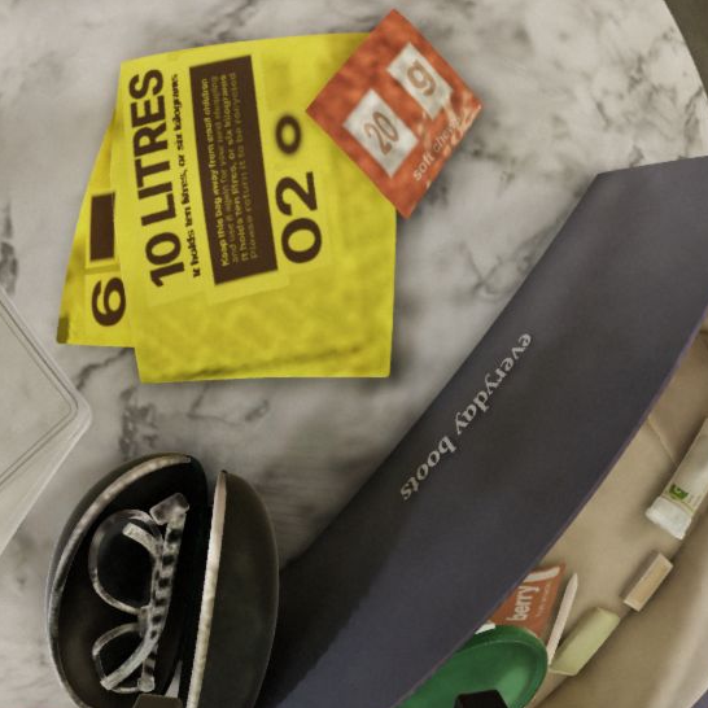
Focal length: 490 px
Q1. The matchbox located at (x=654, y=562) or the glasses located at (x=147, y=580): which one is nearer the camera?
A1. The glasses

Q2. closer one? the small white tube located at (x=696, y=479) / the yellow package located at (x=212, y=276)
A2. The yellow package

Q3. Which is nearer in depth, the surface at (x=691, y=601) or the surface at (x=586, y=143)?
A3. The surface at (x=586, y=143)

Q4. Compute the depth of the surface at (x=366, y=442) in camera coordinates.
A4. Approx. 9.0 inches

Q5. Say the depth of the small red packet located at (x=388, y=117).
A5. Approx. 7.7 inches

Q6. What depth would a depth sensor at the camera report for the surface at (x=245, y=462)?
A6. Approx. 8.5 inches

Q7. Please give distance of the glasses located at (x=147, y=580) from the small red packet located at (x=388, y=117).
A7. Approx. 9.2 inches

